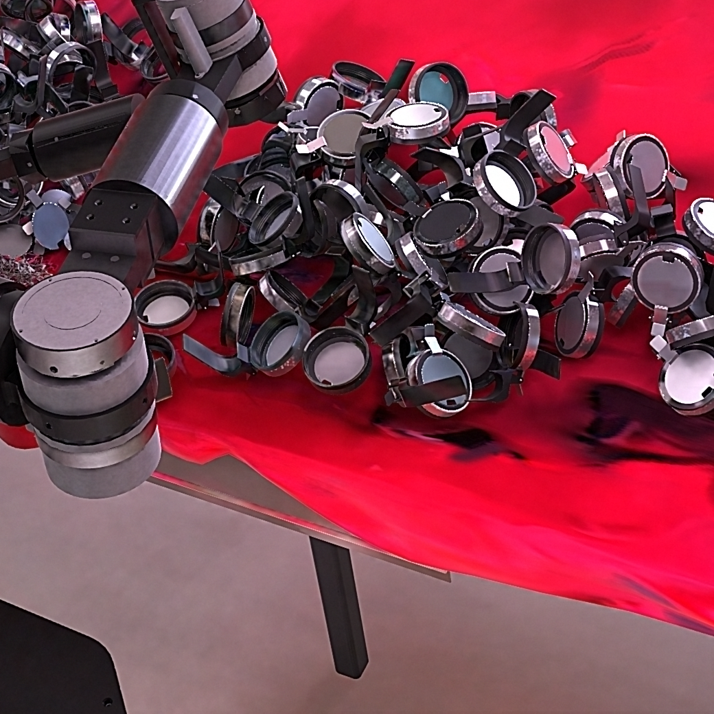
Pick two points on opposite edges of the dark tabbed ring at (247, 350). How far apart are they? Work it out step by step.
Physical size ≈ 12.2 cm
Opposite edges: (201, 362), (310, 336)
Apparent size = sqrt((310 - 201)^2 + (362 - 336)^2) = 112 px
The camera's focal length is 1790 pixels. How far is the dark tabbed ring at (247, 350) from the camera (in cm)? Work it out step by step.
Distance = focal length * physical size / apparent size = 1790 * 12.2 / 112 = 195.0 cm
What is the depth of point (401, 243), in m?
1.89
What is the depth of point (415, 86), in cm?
202.5
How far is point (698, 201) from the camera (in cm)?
188.5
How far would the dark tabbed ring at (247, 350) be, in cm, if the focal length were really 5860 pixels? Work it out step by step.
Distance = focal length * physical size / apparent size = 5860 * 12.2 / 112 = 638.3 cm
